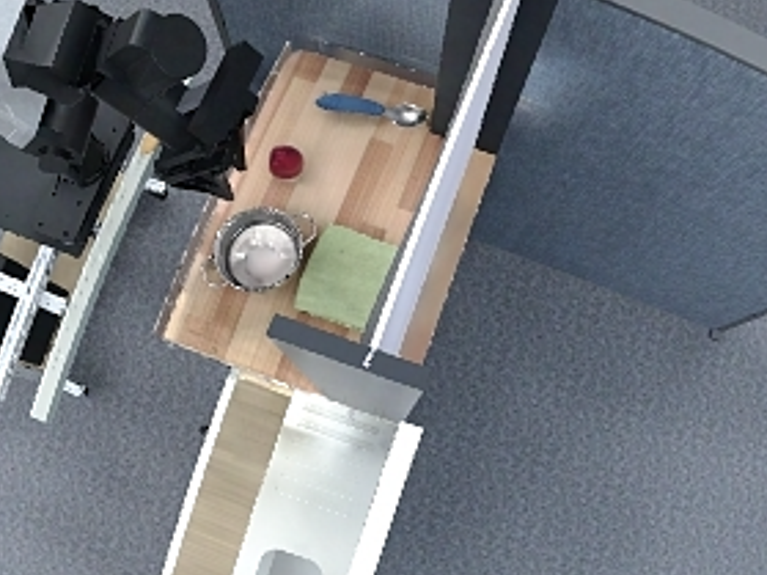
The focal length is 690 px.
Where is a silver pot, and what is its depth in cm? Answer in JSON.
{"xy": [257, 246], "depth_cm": 76.4}
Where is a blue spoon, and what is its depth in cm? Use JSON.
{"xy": [408, 119], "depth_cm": 80.9}
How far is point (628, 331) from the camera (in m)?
1.436
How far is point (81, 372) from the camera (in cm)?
128.4
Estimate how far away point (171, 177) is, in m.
0.616
